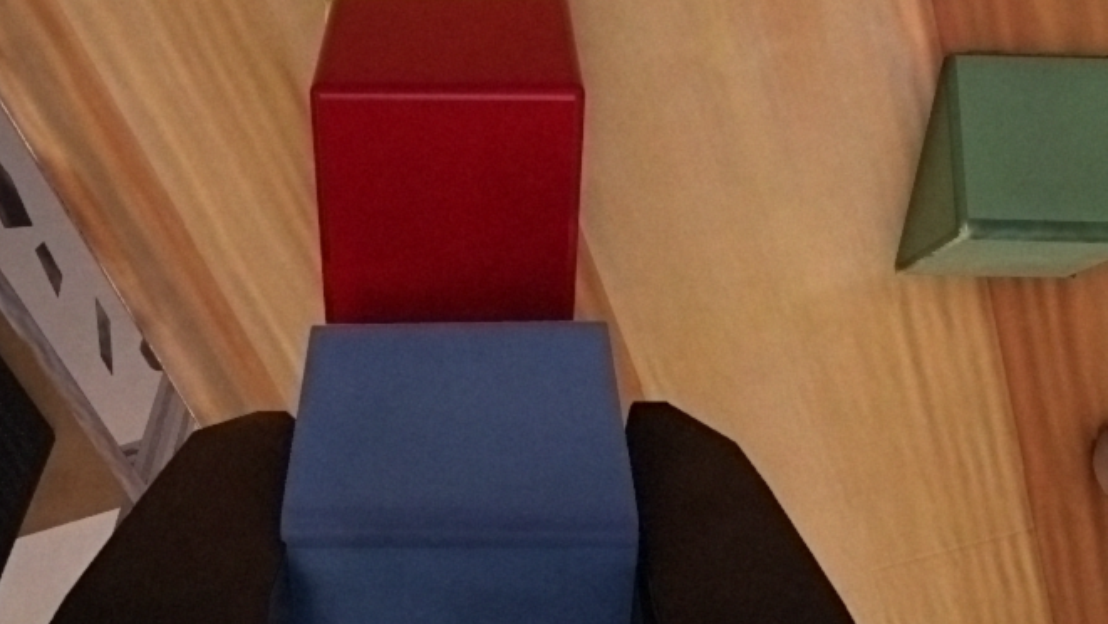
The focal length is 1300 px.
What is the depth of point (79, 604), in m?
0.100
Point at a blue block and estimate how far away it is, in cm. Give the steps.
Location: (495, 591)
Endpoints: (279, 528), (638, 528)
Size in pixels = 638 - 279 = 359 px
True size ≈ 2.9 cm
Depth = focal length · true size / size in pixels = 1300 · 2.9 / 359 = 10.5 cm
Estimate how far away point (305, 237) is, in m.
0.215
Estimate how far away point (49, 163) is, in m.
0.208
